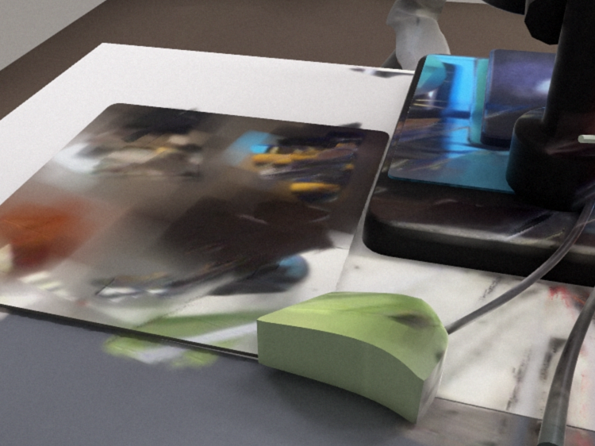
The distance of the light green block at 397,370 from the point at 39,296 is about 23.1 centimetres.
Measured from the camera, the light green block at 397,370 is 32.9 centimetres away.
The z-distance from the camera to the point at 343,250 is 45.0 centimetres.
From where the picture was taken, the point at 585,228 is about 42.3 centimetres away.
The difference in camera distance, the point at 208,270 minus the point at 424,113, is -10.8 centimetres.
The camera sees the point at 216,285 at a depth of 42.6 centimetres.
